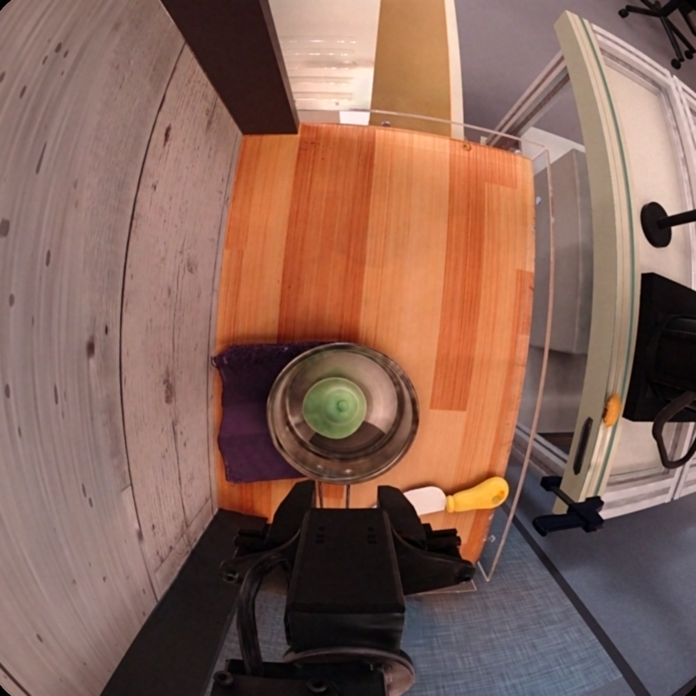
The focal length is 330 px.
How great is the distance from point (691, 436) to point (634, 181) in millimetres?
348

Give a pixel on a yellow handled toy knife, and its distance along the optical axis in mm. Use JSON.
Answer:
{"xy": [423, 501], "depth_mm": 251}

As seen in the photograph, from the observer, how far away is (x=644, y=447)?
0.305m

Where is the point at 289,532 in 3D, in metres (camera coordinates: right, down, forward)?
(-0.024, 0.076, 0.122)

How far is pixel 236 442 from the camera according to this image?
0.786ft

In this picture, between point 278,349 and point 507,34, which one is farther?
point 507,34

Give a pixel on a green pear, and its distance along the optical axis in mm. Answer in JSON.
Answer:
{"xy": [335, 404], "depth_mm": 186}

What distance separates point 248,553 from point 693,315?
457 millimetres

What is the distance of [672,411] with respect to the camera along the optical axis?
0.623 ft

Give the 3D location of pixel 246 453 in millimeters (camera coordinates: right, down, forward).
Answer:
(-78, 81, 240)

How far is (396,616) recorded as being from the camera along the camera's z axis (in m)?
0.060

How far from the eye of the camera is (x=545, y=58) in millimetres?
668

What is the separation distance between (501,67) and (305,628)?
120.4 centimetres

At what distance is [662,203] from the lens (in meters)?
0.271

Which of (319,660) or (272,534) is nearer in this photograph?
(319,660)

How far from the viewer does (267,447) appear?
0.786 ft

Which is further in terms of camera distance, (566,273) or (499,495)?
(566,273)

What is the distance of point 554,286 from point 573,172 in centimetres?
20.1

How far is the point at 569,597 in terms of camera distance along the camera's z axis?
24.4cm
